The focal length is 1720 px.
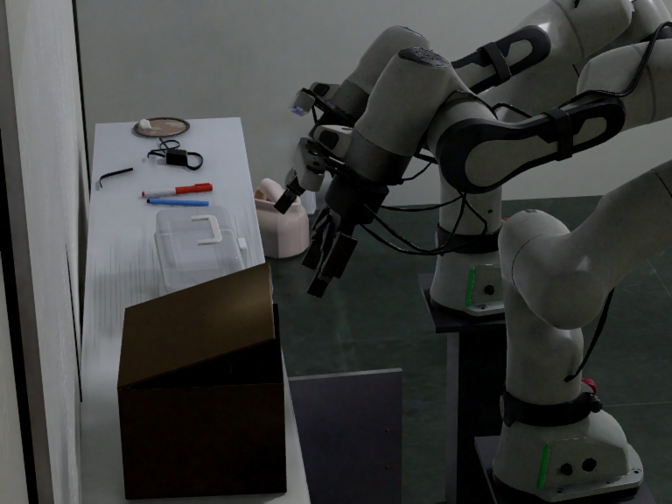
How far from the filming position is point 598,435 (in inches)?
99.49

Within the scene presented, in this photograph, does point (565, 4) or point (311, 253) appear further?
point (565, 4)

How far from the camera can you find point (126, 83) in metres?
4.56

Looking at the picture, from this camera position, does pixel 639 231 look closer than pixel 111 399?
Yes

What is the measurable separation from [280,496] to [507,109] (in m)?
0.79

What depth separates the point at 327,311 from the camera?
4191 mm

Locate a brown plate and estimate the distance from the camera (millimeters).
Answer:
(148, 126), 4001 millimeters

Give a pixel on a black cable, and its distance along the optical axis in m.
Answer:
[179, 156], 3.790 m

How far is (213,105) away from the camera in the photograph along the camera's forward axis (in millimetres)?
4610

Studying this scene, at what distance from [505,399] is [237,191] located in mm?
1272

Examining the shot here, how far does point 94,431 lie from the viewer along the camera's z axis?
2757 millimetres

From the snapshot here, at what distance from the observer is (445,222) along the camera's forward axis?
10.029ft

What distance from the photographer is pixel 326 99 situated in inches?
110.60

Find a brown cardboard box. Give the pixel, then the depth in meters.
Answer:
(246, 428), 2.532 meters

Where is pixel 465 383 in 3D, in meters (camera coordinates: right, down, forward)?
(0.239, 0.242, 3.168)

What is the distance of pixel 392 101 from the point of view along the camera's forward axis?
2.24m

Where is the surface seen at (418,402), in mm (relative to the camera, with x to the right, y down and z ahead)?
(182, 331, 3779)

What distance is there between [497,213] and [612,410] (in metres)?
0.86

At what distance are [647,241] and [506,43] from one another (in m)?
0.48

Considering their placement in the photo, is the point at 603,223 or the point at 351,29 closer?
the point at 603,223
